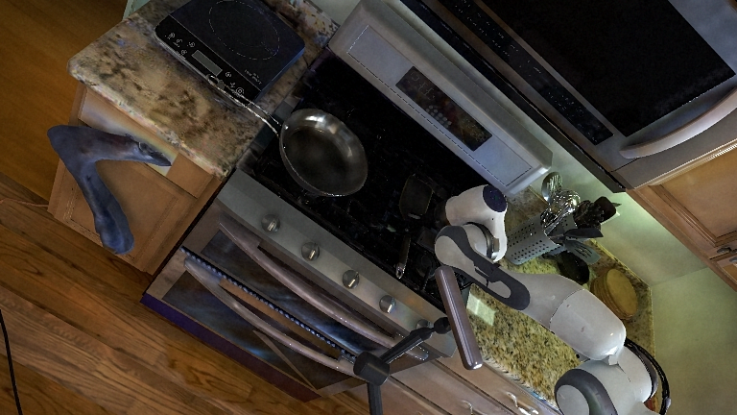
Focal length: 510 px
Prompt: What's the distance from my viewpoint to the stove grate near <386, 225>?
Response: 143cm

Prompt: What distance is there between the point at <83, 70> and the steel frying pan near <308, 155>?
Response: 56cm

Prompt: Pick the farther one: the round mat near <621, 296> or the steel frying pan near <308, 155>.
Response: The round mat

Prompt: camera to the oven door near <283, 347> distance pls
Response: 170cm

Prompt: Along the viewing direction, how far away is the point at <129, 123>?
Response: 123cm

